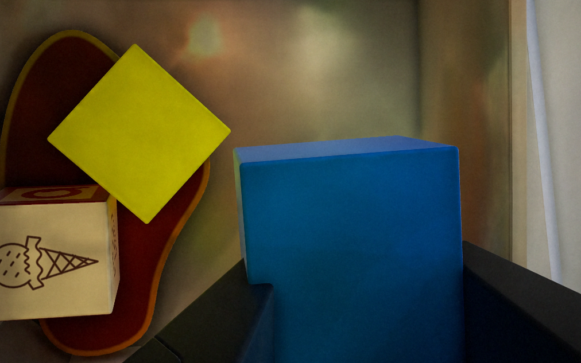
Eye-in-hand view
true distance the long blue block at (348, 228) to the yellow cube at (161, 144) - 7.6 cm
camera depth of the long blue block at (348, 228) - 8.9 cm
nearest pick (the spot at pixel (425, 25), the spot at pixel (109, 217)) - the spot at pixel (109, 217)
direct distance the spot at pixel (366, 319)–the spot at pixel (467, 121) - 9.8 cm
distance from camera to the yellow cube at (161, 144) - 15.4 cm
farther-by the spot at pixel (416, 113) vs the spot at pixel (366, 319) - 11.8 cm
